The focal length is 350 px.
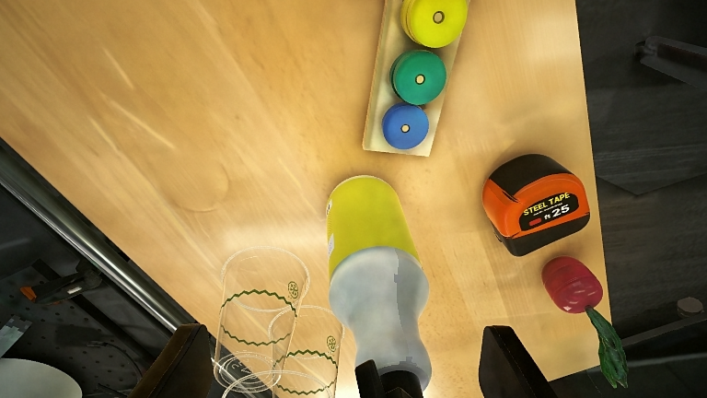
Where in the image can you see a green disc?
(431, 77)

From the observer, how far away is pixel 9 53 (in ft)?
0.838

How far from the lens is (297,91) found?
11.20 inches

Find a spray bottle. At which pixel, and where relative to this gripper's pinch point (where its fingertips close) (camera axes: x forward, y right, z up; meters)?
(376, 251), offset (0.109, 0.017, 0.009)

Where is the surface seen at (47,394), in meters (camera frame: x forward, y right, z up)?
(0.494, -0.428, -0.273)

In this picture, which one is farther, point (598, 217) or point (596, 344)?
point (596, 344)

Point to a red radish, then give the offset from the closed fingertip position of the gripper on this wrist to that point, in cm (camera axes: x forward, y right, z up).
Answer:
(578, 292), offset (24.0, 23.1, -5.2)

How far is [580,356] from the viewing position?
1.631 ft

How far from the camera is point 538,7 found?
0.267 meters

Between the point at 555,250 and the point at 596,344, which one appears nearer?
the point at 555,250

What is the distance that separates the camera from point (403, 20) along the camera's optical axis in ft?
0.793

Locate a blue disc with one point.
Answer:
[391,136]

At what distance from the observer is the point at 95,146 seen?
0.965ft

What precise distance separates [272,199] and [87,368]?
47.4 centimetres

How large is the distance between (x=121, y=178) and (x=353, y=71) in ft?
0.731

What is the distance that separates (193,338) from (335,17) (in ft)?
0.784

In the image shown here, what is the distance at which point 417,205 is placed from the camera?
0.349 metres

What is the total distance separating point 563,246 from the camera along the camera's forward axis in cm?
39.1

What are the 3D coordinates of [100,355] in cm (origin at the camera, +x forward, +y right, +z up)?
(53.4, -38.2, -23.6)

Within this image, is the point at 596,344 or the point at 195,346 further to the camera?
the point at 596,344

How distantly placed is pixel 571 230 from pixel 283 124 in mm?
271
